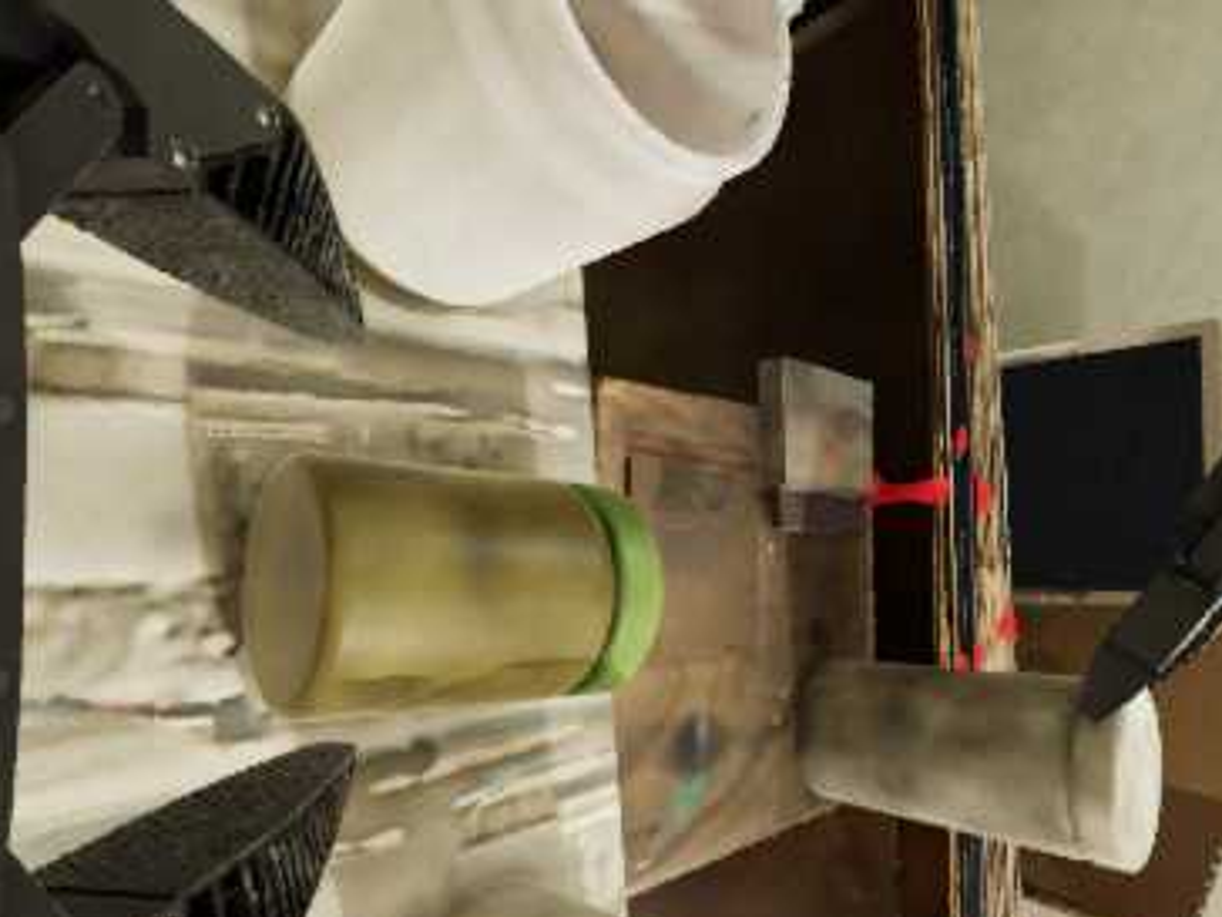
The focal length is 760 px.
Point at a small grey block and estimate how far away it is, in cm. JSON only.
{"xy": [804, 458], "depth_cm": 51.3}
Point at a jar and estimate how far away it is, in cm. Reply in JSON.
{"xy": [1102, 807], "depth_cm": 39.5}
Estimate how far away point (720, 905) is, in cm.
75.0
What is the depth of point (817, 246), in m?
0.668
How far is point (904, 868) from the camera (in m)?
0.614
